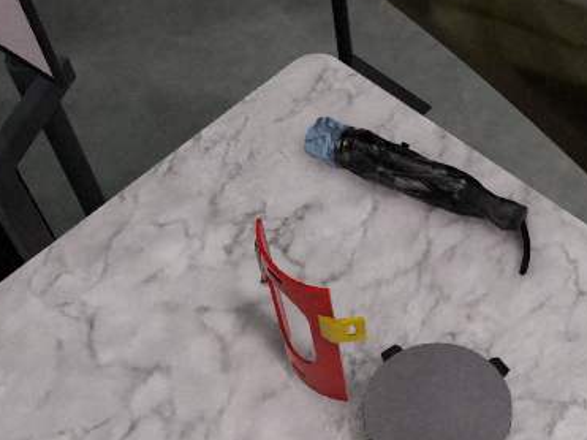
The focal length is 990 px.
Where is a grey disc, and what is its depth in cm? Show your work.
Location: (426, 417)
Edges: (362, 410), (512, 410)
Span in the image = 512 - 362 = 150 px
Real span ≈ 13.1 cm
Distance from the camera = focal length * real span / span in the image = 990 * 13.1 / 150 = 86.5 cm
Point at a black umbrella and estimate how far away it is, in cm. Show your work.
Location: (484, 204)
Edges: (315, 123), (530, 244)
Span in the image = sqrt((530 - 315)^2 + (244 - 123)^2) = 247 px
Real span ≈ 26.6 cm
Distance from the camera = focal length * real span / span in the image = 990 * 26.6 / 247 = 106.6 cm
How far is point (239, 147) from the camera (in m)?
1.120
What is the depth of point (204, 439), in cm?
92.7
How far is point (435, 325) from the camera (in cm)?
97.5
